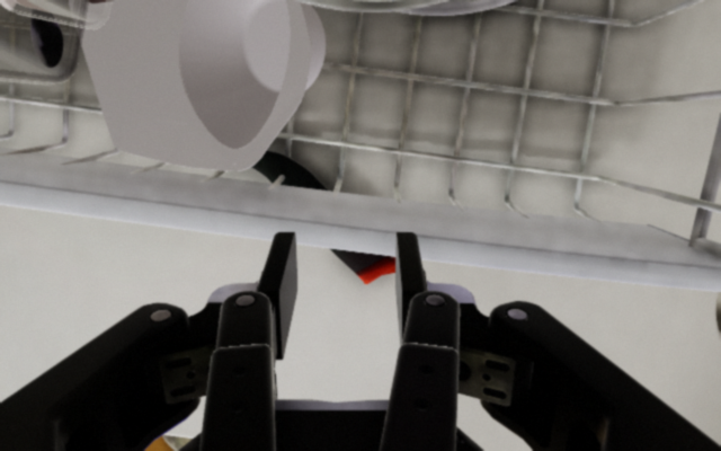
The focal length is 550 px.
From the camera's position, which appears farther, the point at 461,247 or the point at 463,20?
the point at 463,20

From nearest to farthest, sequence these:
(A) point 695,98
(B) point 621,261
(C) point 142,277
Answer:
(B) point 621,261 < (A) point 695,98 < (C) point 142,277

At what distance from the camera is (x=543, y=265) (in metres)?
0.220

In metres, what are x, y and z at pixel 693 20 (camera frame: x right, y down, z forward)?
(0.197, -0.121, 0.326)

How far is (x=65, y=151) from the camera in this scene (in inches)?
13.80

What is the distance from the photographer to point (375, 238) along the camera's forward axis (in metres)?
0.220

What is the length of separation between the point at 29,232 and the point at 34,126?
0.069m

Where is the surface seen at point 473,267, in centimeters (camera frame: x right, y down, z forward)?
(7.3, 2.7, 35.8)

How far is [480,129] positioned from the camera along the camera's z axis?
0.341 m

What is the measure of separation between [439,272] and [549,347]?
0.245 metres

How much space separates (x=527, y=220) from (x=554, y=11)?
0.129 m

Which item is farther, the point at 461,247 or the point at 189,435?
the point at 189,435

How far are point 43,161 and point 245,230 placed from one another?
0.137 m

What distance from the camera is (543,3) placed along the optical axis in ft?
1.072

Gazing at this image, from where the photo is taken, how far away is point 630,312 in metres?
0.360

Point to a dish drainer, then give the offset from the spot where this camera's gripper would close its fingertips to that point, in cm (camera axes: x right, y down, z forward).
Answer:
(438, 224), offset (4.0, -1.2, 6.8)

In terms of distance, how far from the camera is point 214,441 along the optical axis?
0.088 m

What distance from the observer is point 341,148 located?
34.1cm
